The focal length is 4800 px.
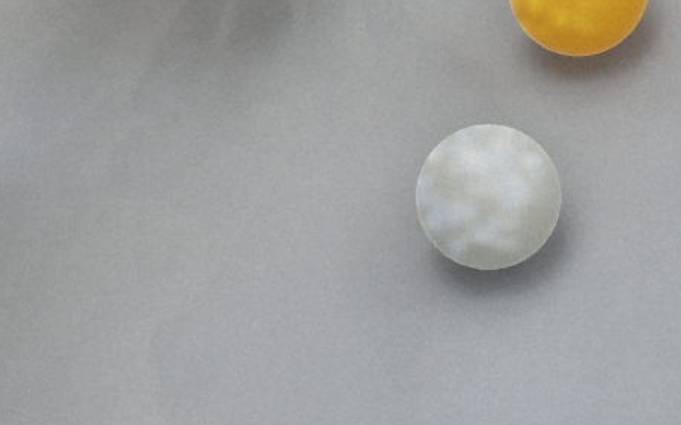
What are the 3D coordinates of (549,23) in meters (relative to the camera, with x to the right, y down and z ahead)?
(0.060, -0.054, 1.375)

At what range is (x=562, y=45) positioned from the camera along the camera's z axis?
4.529 feet

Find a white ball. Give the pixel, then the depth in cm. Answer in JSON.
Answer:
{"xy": [463, 186], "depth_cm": 132.5}

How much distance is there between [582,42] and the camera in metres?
1.38

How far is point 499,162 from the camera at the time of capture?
132.5cm

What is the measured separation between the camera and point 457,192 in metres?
1.32

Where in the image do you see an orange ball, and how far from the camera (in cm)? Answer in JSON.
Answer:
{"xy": [565, 6], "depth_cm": 137.0}

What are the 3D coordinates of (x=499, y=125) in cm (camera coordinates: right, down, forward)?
(4.4, -2.4, 134.0)

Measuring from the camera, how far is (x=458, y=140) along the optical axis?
52.49 inches

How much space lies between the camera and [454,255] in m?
1.34

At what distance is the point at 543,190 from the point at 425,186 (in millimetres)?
33

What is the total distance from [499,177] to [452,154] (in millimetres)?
16

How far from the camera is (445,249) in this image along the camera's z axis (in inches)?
52.61

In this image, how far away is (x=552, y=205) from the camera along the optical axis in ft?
4.37
